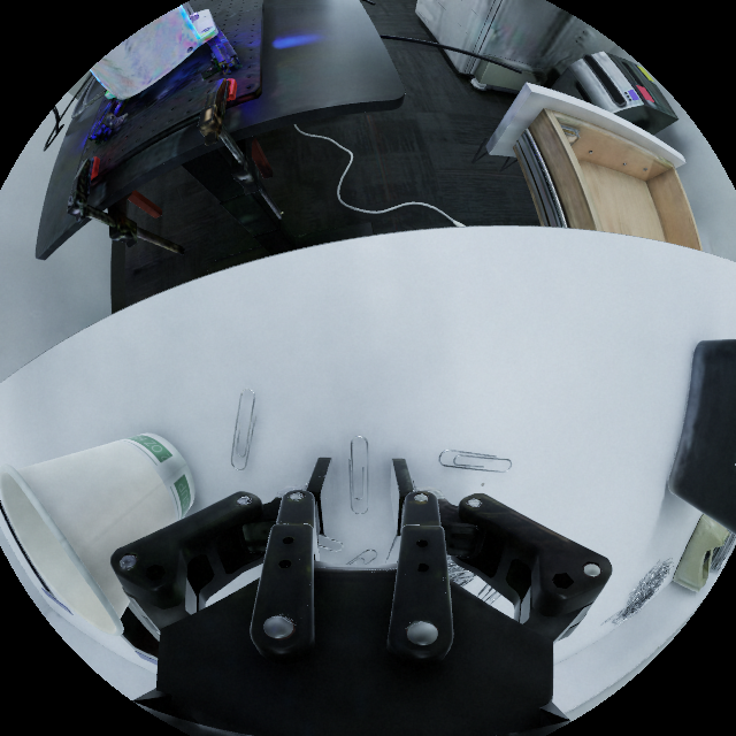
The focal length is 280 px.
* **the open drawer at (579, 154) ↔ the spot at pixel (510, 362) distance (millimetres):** 435
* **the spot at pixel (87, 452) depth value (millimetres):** 84
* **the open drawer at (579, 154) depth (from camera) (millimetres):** 261
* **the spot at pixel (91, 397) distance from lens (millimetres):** 137
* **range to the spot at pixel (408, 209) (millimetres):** 939
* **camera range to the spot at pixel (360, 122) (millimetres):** 891
